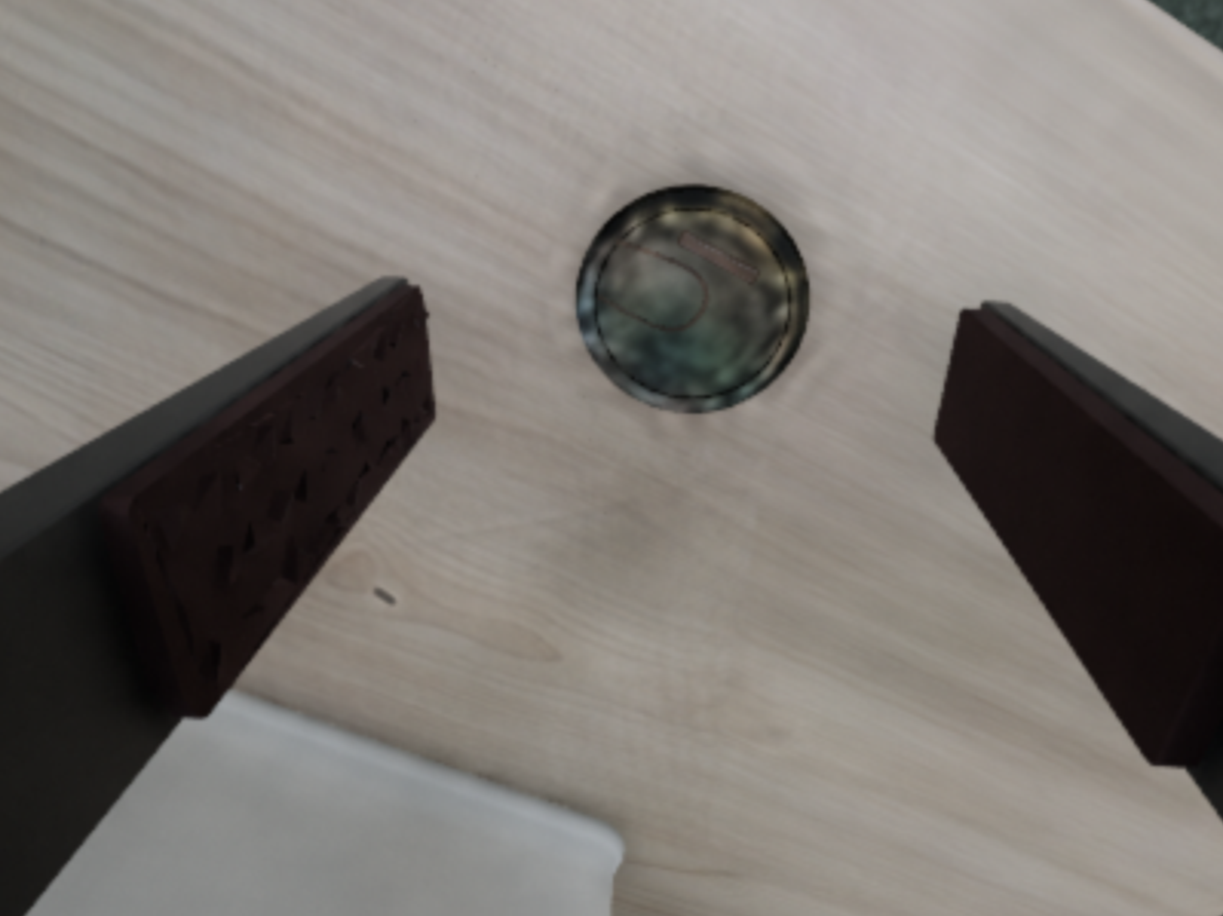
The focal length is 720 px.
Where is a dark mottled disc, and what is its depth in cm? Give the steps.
Location: (724, 314)
Edge pixels: (576, 298), (808, 298)
Span in pixels = 808 - 576 = 232 px
Physical span ~ 4.8 cm
Distance from the camera = focal length * physical span / span in pixels = 720 * 4.8 / 232 = 14.9 cm
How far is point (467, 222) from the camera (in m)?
0.145
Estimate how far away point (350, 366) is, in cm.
7.3
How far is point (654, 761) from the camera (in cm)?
21.1
